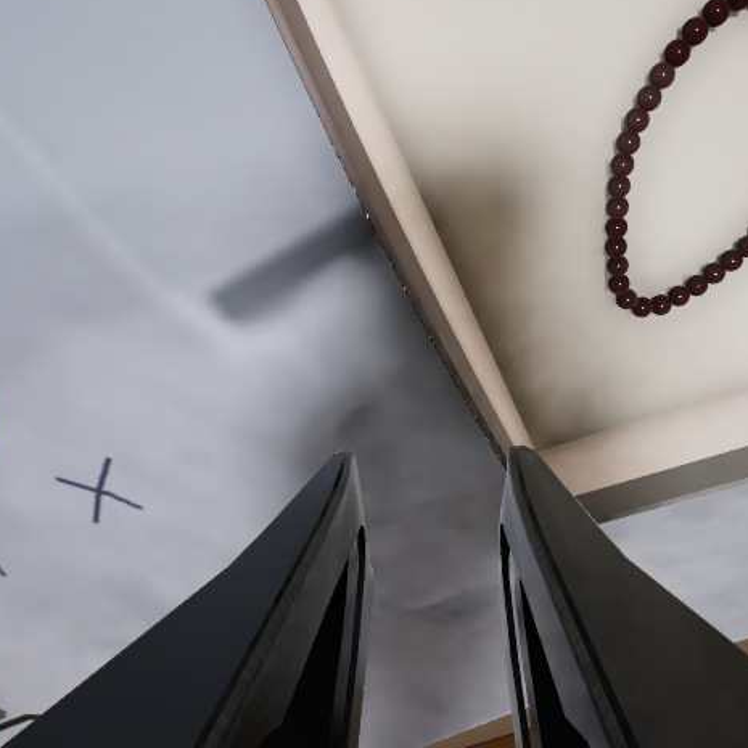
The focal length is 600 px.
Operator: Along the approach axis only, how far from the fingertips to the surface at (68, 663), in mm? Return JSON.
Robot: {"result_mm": 71}
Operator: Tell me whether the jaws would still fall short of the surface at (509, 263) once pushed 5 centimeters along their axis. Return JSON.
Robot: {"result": true}
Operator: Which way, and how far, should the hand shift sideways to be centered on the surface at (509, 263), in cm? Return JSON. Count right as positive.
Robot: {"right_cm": 2.1}
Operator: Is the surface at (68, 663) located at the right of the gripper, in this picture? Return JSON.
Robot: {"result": false}
